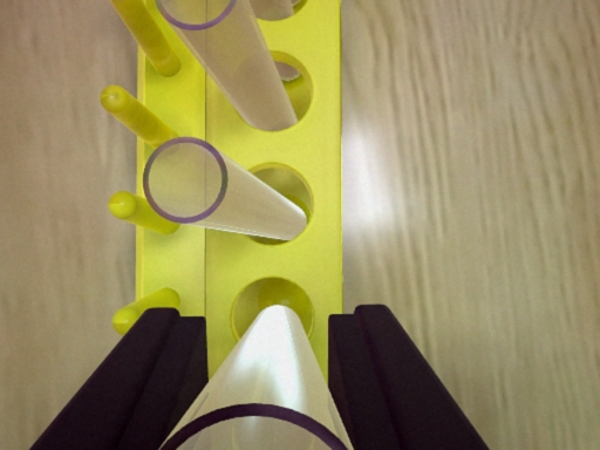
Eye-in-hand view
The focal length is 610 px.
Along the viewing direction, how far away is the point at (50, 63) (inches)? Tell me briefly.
The point at (50, 63) sits 10.2in from the camera.
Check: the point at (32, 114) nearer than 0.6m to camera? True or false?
True
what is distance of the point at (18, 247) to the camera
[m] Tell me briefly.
Measured from the camera, the point at (18, 247) is 0.256m away.
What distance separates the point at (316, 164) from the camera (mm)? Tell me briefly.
Along the camera's viewing axis, the point at (316, 164) is 174mm out.
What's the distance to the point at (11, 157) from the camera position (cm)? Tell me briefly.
From the viewpoint of this photo, the point at (11, 157) is 25.8cm away.
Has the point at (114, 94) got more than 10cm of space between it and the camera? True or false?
True
